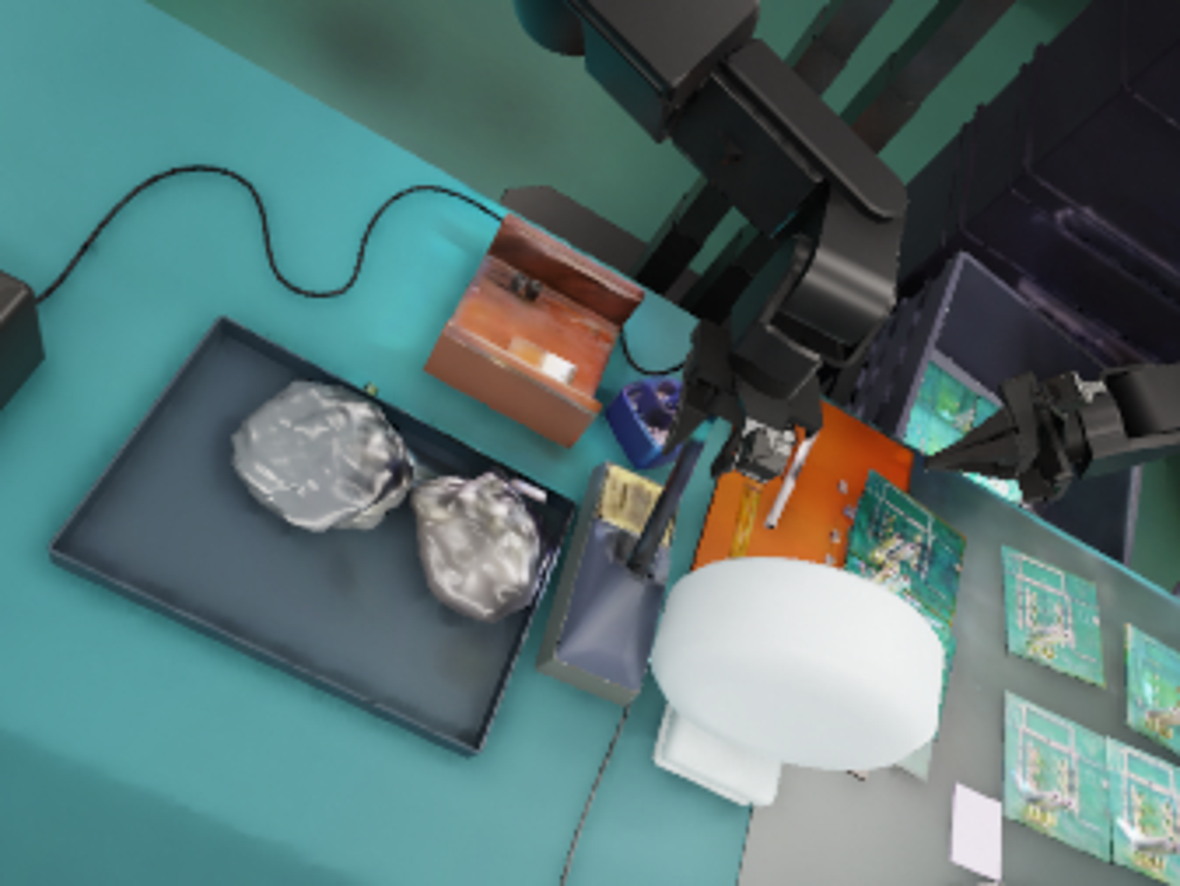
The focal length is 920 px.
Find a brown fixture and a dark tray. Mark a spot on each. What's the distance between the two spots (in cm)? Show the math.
Brown fixture: at (516, 330), depth ~ 84.5 cm
Dark tray: at (169, 534), depth ~ 66.6 cm
Offset in the image plane ~ 30.3 cm
Depth offset = 84.5 - 66.6 = 17.9 cm
Straight-line distance = sqrt(offset in the image plane**2 + depth offset**2) = sqrt(30.3**2 + 17.9**2) = 35.2 cm
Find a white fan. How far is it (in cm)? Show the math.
Position in the image: (831, 653)
Edge pixels: (659, 681), (941, 681)
Size in the image = 941 - 659 = 282 px
Physical size ~ 19.0 cm
Depth = focal length * physical size / size in the image = 920 * 19.0 / 282 = 62.0 cm
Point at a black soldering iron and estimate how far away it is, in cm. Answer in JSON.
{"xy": [667, 495], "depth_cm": 72.2}
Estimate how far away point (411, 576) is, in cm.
72.1
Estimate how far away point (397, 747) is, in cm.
66.6
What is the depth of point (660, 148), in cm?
220.8
